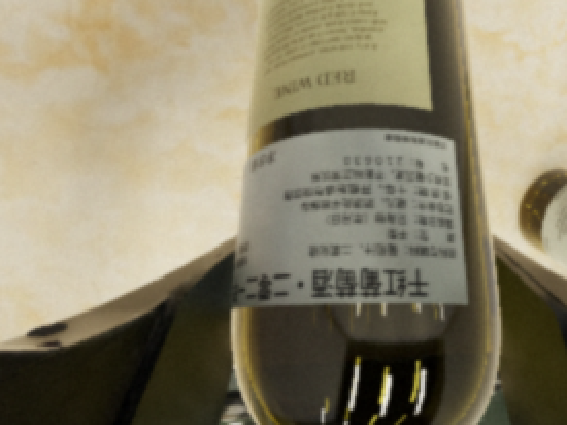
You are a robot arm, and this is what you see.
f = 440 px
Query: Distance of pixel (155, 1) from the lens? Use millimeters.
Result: It's 248 millimeters away.
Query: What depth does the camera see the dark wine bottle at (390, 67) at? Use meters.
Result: I'd estimate 0.107 meters.
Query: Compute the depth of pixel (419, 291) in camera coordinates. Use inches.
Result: Looks like 3.7 inches.
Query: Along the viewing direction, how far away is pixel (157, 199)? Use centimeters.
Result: 28.8 centimeters.
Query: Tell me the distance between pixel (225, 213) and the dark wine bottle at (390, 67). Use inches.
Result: They're about 8.0 inches apart.
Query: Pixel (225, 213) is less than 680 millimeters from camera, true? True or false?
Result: true
